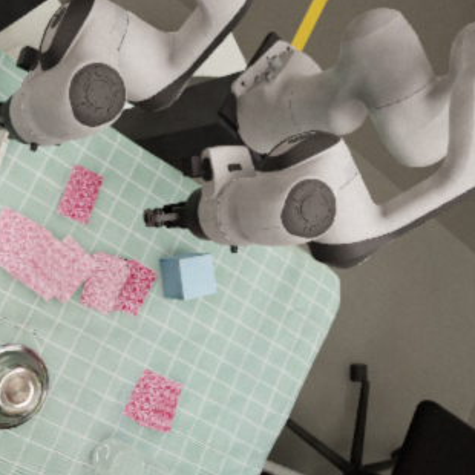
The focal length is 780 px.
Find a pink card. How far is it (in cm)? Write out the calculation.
Position in the image: (78, 192)
Endpoints: (71, 218), (89, 170)
Size in the image = sqrt((89 - 71)**2 + (218 - 170)**2) = 51 px
True size ~ 8.8 cm
Distance = focal length * true size / size in the image = 780 * 8.8 / 51 = 134.6 cm
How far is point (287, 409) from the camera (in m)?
1.516
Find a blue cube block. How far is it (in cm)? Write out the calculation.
Position in the image: (186, 279)
Endpoints: (160, 279), (214, 273)
Size in the image = sqrt((214 - 160)**2 + (279 - 273)**2) = 54 px
True size ~ 9.6 cm
Distance = focal length * true size / size in the image = 780 * 9.6 / 54 = 138.7 cm
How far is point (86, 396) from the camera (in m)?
1.297
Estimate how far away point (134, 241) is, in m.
1.345
